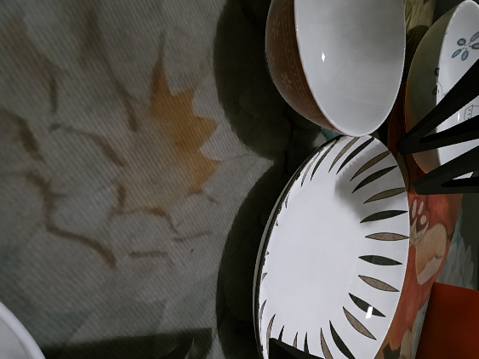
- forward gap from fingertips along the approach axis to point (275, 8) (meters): 0.01
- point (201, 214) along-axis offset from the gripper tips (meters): 0.03
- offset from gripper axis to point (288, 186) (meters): right 0.03, up 0.08
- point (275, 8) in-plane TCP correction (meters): right 0.02, up 0.17
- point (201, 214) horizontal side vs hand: left
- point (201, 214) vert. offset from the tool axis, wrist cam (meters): up 0.07
